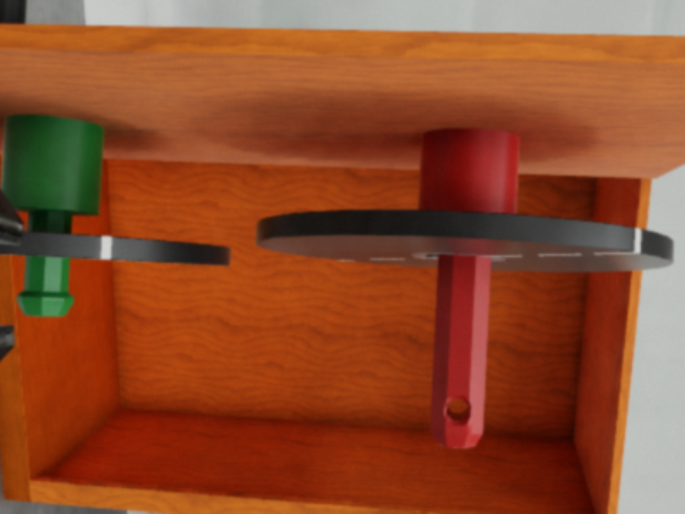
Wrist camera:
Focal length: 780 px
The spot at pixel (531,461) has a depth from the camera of 0.480 metres.
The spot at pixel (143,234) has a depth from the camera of 0.523 metres.
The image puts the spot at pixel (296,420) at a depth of 0.536 metres.
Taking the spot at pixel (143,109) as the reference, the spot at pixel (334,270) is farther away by 0.254 metres.
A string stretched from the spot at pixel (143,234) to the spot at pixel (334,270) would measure 0.130 metres.
